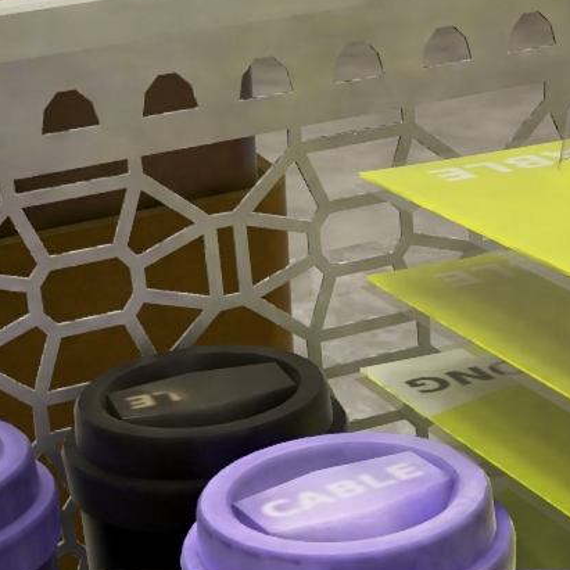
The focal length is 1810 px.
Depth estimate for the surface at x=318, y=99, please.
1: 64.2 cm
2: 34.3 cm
2: 34.3 cm
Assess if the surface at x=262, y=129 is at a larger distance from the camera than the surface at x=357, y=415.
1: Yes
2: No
2: No
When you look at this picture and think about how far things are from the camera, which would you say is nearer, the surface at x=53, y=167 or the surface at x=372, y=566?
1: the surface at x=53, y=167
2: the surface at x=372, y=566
2: the surface at x=372, y=566
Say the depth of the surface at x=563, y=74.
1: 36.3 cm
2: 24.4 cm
1: 36.3 cm
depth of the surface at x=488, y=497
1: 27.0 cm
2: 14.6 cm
1: 27.0 cm
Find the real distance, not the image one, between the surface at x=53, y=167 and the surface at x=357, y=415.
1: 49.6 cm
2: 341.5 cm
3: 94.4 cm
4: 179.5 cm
4: 179.5 cm
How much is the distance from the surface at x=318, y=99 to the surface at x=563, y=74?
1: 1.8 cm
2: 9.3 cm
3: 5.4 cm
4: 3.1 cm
3: 5.4 cm
